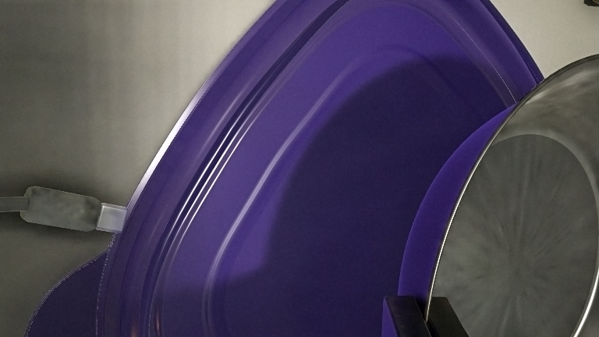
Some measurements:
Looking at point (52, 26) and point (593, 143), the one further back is point (593, 143).
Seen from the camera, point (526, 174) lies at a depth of 208 millimetres.
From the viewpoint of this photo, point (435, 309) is 157 millimetres away.
